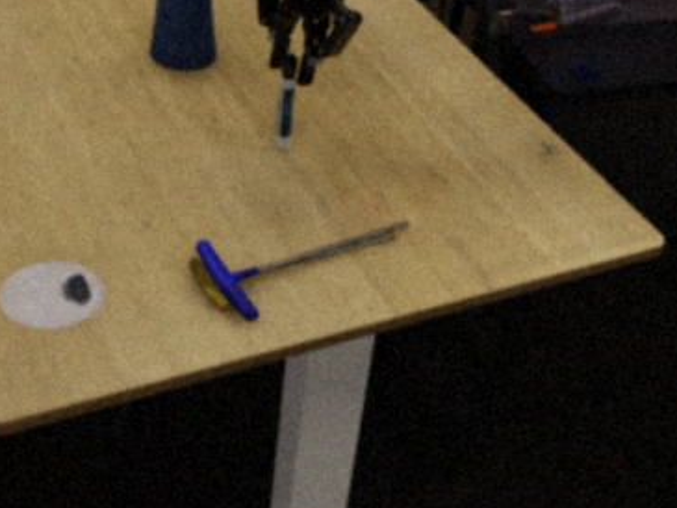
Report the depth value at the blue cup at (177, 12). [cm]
144

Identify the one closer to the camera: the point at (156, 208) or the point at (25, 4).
point at (156, 208)

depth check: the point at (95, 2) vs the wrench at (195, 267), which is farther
point at (95, 2)

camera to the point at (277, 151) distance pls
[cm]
137

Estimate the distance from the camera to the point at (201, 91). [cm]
145

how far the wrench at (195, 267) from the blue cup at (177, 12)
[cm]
42

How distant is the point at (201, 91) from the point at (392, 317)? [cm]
45

